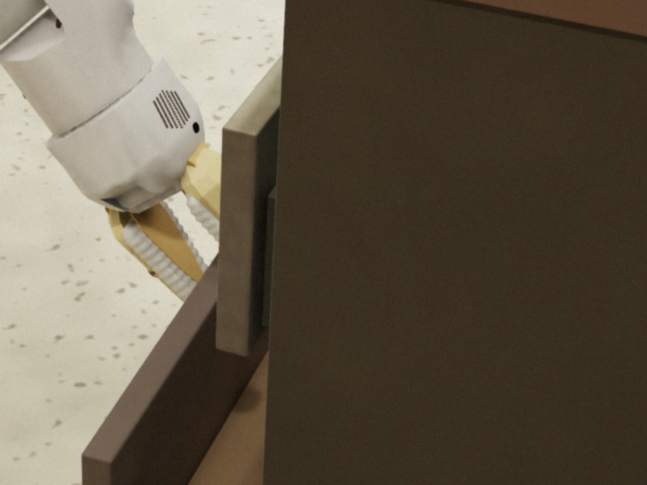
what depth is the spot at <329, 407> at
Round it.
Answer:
Depth: 108 cm.
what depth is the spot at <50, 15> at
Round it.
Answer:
Depth: 128 cm.
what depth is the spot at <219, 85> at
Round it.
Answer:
Depth: 255 cm.
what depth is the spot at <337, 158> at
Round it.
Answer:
Depth: 99 cm.
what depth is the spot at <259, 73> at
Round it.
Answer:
Depth: 258 cm.
